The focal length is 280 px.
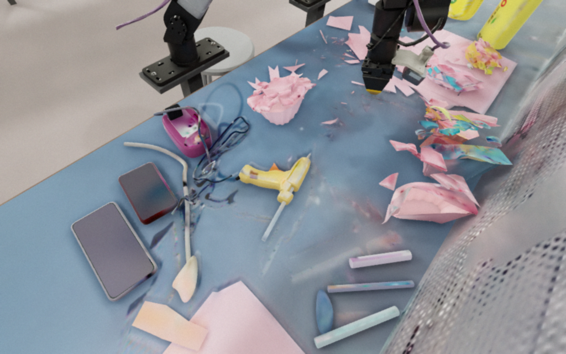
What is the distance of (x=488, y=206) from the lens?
0.426m

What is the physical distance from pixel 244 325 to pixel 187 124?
14.49 inches

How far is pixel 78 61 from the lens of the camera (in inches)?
68.93

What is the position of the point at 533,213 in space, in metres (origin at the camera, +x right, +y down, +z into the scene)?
(0.278, 0.040, 0.308)

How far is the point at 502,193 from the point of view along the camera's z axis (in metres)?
0.418

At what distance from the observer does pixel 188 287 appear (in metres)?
0.395

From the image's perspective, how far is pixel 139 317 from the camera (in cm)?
38.7

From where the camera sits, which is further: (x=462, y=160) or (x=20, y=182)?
(x=20, y=182)

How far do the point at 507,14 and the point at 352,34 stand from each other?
41.6 centimetres

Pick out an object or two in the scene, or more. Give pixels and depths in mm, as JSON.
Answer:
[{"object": "cream leaf-shaped tag", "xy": [186, 280], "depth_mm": 399}, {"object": "crumpled pink paper", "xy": [416, 203], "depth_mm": 522}, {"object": "phone", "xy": [111, 250], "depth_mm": 424}]

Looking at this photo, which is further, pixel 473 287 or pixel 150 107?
pixel 150 107

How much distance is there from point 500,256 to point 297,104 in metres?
0.410

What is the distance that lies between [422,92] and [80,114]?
1689 mm

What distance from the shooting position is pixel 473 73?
748 millimetres

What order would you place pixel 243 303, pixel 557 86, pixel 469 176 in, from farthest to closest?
pixel 557 86, pixel 469 176, pixel 243 303

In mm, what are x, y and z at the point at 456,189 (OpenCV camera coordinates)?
(280, 21, 445)

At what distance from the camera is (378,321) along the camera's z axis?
1.304 feet

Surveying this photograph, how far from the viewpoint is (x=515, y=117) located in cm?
66.0
